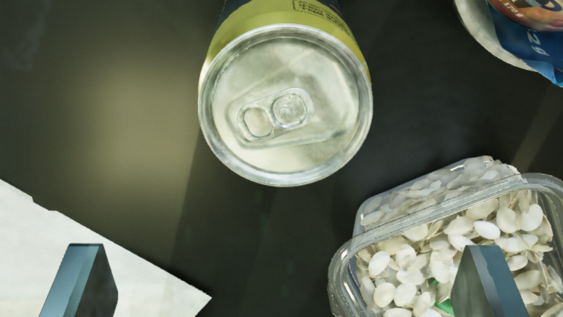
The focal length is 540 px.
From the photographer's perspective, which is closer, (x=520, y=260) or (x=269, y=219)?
(x=520, y=260)

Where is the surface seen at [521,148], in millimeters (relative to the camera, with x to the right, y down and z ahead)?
(151, -6, 338)

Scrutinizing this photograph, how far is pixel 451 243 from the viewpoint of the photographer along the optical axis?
30.5 centimetres

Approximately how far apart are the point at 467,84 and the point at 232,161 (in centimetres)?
19.3

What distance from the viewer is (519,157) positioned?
0.341 meters

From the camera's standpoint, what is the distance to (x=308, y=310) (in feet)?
1.315

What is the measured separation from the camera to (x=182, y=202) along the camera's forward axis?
35.3 cm

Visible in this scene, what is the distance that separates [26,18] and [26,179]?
0.343 ft

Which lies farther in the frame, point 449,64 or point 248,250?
point 248,250

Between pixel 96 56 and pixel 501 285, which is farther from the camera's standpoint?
pixel 96 56

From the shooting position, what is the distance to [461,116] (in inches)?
12.86

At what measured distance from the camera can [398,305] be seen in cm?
32.9

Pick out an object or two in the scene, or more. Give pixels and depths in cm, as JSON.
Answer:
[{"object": "drink can", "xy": [292, 82], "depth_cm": 16.4}, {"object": "seed", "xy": [386, 296], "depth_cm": 32.4}]

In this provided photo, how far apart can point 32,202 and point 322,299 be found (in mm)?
212

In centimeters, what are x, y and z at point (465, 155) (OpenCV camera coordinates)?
(11.6, -0.2, 34.0)

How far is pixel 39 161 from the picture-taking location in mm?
337

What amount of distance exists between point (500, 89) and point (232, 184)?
174mm

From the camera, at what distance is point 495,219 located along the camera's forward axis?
0.987 feet
